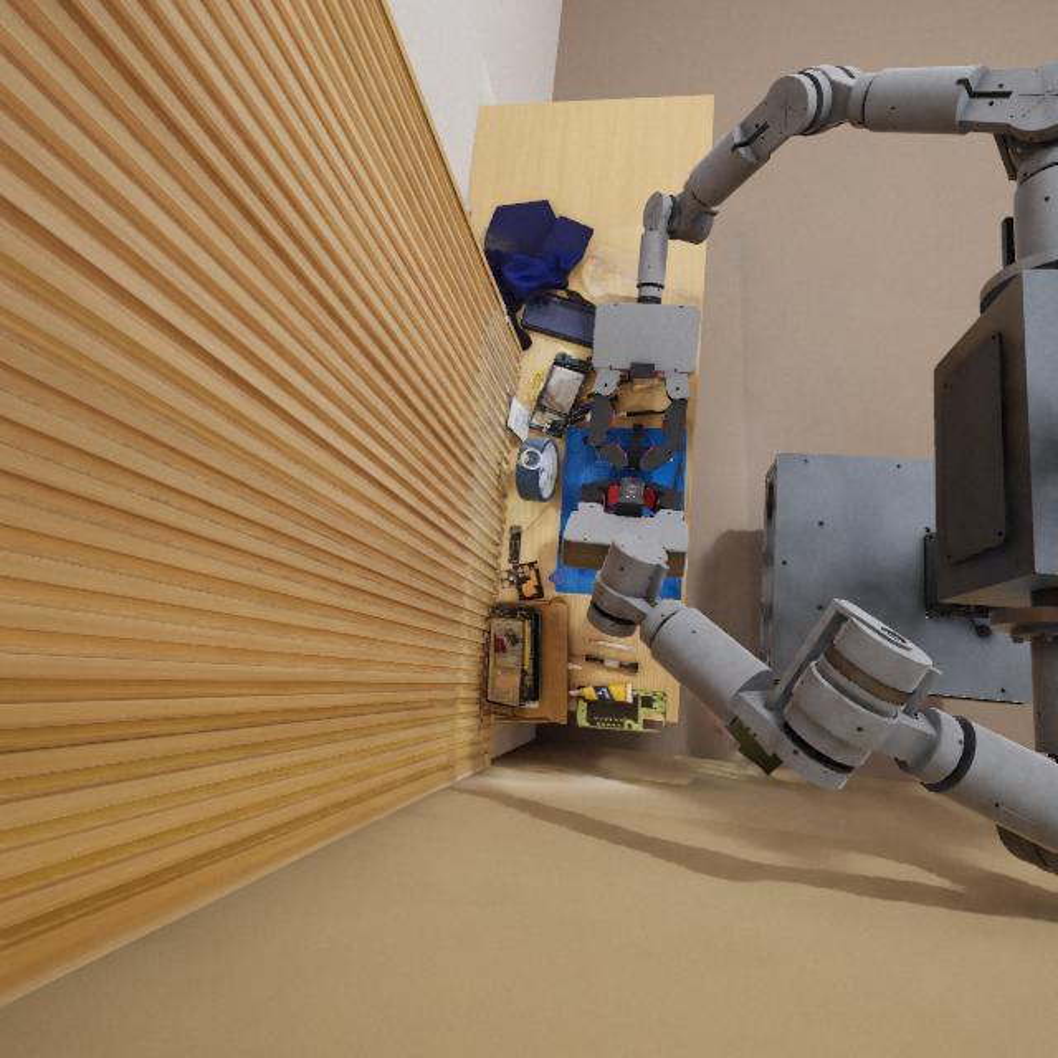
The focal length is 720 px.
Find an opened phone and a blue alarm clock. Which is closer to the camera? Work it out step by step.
Opened phone: at (569, 377), depth ~ 139.1 cm
Blue alarm clock: at (536, 478), depth ~ 124.4 cm
Compare the depths: 124.4 < 139.1
Closer: blue alarm clock
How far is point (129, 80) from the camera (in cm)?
39.3
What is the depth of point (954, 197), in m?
2.128
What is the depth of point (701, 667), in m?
0.716
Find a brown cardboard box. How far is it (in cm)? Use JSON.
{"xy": [554, 629], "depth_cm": 127.0}
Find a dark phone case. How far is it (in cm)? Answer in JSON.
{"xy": [539, 313], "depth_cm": 143.5}
